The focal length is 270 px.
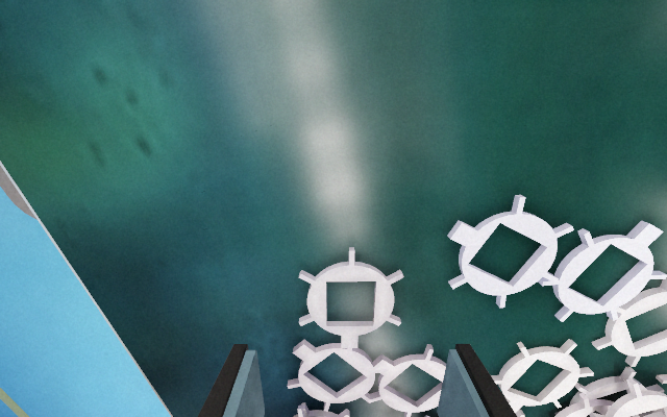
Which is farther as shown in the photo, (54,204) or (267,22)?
(54,204)

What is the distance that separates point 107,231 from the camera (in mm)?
109

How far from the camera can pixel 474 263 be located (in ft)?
0.378

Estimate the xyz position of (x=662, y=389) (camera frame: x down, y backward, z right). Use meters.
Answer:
(0.091, -0.138, 0.166)

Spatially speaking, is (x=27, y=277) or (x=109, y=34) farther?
(x=27, y=277)

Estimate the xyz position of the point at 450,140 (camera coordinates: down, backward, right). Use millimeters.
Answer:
(-24, -97, 42)

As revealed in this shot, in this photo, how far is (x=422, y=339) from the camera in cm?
13.0

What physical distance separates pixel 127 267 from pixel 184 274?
0.93 inches

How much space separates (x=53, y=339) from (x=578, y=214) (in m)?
1.708

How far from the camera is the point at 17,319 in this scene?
109.5 cm

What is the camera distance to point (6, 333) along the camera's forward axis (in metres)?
1.119

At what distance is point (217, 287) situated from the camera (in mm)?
119

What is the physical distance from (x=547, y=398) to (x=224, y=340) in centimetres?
16.5

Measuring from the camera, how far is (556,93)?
0.301 feet

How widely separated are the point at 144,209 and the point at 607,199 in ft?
0.586

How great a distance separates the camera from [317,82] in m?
0.090

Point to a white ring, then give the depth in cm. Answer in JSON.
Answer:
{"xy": [343, 270], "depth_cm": 11.2}
